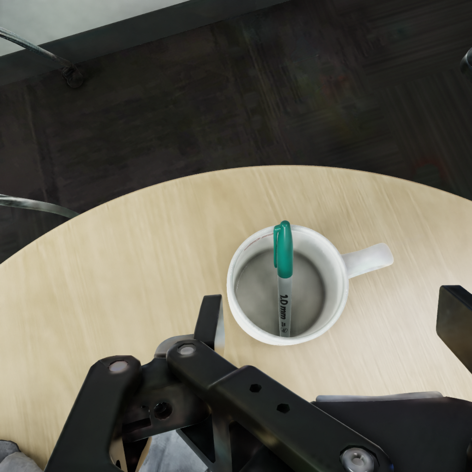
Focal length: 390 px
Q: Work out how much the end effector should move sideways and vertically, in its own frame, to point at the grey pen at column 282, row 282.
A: left: 0.4 centimeters, then down: 5.2 centimeters
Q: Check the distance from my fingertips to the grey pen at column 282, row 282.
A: 14.6 centimeters
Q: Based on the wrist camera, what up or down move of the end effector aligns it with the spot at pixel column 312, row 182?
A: up: 1.1 centimeters
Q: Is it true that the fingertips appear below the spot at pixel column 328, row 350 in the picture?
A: no
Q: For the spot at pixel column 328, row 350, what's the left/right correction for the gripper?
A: right: 4.6 centimeters
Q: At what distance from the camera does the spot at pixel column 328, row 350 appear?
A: 37.1 centimeters
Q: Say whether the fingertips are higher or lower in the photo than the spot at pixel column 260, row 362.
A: higher
